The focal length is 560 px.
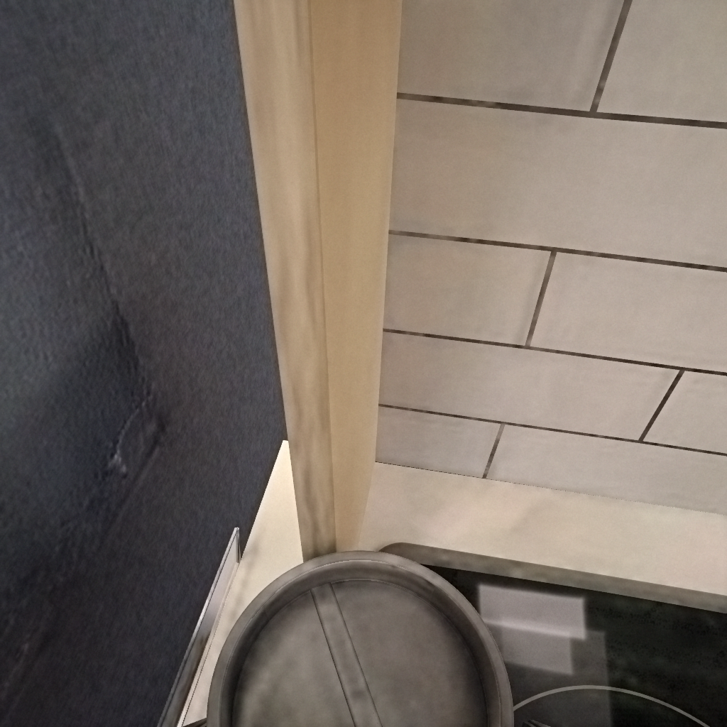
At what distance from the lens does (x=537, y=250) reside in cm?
15.8

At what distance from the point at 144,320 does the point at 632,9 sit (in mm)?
362

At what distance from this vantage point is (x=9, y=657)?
30.1 cm

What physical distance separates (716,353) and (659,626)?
0.093 m

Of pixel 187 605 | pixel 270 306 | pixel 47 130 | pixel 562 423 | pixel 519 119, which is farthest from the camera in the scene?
pixel 270 306

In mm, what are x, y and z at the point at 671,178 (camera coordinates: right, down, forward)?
(76, -46, 138)

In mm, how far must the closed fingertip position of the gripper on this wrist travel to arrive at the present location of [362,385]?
87

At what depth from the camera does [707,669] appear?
17.7 centimetres

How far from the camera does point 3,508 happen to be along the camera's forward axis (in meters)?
0.288

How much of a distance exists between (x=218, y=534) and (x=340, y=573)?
0.465 meters

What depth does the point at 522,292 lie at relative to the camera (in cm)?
16.8

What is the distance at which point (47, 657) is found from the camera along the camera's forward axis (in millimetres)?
331

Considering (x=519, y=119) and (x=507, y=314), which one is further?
(x=507, y=314)

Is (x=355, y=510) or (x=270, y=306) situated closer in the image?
(x=355, y=510)

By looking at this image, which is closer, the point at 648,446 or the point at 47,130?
the point at 648,446

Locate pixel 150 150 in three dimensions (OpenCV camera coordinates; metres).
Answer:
(-0.150, -0.150, 0.395)

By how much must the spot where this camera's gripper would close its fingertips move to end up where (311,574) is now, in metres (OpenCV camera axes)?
(-0.015, -0.038, 0.004)

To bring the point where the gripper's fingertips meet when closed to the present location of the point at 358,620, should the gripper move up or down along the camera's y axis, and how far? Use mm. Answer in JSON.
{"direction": "up", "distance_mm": 27}

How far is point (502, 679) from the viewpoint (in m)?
0.123

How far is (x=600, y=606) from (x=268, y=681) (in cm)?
12.0

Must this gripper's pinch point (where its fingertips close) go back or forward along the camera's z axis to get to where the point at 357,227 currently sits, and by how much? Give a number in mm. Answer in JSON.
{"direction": "back", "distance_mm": 28}

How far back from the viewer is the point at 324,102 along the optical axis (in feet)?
0.245

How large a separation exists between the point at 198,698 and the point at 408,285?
0.470 feet

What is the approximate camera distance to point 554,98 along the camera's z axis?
131 millimetres

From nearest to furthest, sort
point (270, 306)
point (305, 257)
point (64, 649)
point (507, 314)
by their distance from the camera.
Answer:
point (305, 257) → point (507, 314) → point (64, 649) → point (270, 306)

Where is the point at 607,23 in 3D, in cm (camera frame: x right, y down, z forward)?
(5.2, -7.2, 11.9)
